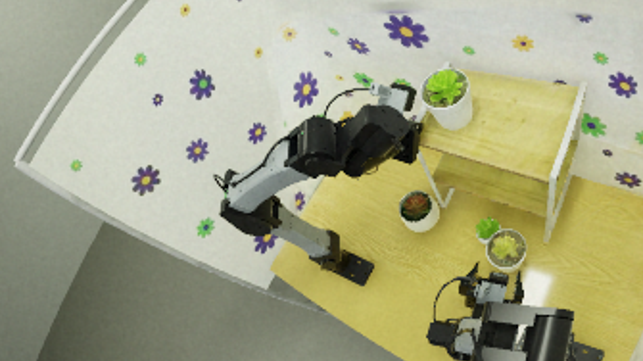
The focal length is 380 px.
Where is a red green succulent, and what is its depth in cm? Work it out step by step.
Location: (419, 202)
Edge pixels: (405, 224), (431, 197)
Span in the image = sqrt((431 - 405)^2 + (224 - 197)^2) = 37 px
Actual span: about 9.7 cm
Depth = focal length * actual span / span in the image = 380 * 9.7 / 37 = 99.6 cm
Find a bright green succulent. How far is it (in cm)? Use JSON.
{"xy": [436, 95], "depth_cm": 66.1}
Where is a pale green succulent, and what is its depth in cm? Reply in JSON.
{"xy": [507, 250], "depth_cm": 74.1}
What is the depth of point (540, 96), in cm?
64.8
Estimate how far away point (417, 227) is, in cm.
92.9
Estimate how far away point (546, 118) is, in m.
0.62
